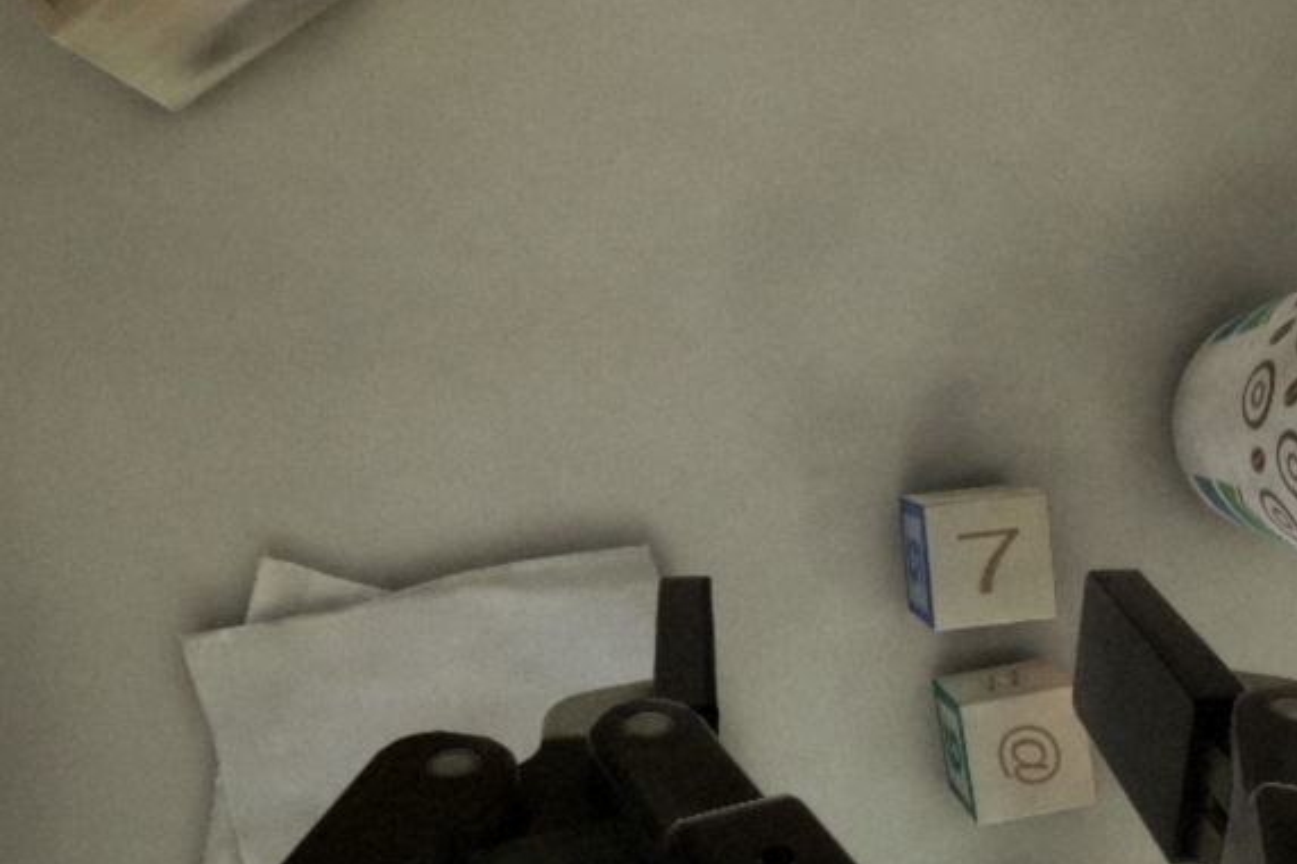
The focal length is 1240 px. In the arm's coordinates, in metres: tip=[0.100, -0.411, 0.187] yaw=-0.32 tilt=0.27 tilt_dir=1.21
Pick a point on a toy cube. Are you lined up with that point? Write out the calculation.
Toy cube: pixel (964, 572)
Going straight down, the gripper lands at: (785, 528)
Offset right in the image ≈ 0.039 m
Offset up in the image ≈ -0.008 m
Image right, in the arm's axes = (cos(yaw), sin(yaw)) = (cos(-0.32), sin(-0.32)) = (0.949, -0.315)
Image up, in the arm's axes = (-sin(yaw), cos(yaw)) = (0.315, 0.949)
Move = offset right · image right + offset up · image up = 0.039 · (0.949, -0.315) + (-0.008) · (0.315, 0.949) = (0.034, -0.020) m
New position = tip + move = (0.100, -0.411) + (0.034, -0.020) = (0.134, -0.431) m
Distance to move = √(0.034² + (-0.020)²) = 0.039 m
Lined up (within 0.02 m)? 0.039 ≥ 0.02, so no
